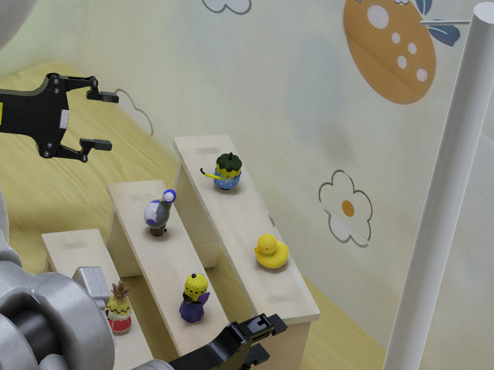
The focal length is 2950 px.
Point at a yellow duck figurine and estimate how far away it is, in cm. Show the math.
Pixel: (266, 243)
Opposite edges: (257, 242), (285, 262)
Apparent span = √((285 - 257)² + (262 - 242)²) = 34 px
Actual span ≈ 3.7 cm
Depth = focal length · actual span / apparent span = 2950 · 3.7 / 34 = 321.0 cm
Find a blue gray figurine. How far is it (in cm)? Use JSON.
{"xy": [160, 210], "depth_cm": 308.5}
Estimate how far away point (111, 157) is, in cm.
338.8
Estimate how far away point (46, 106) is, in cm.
315.2
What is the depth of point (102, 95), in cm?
316.3
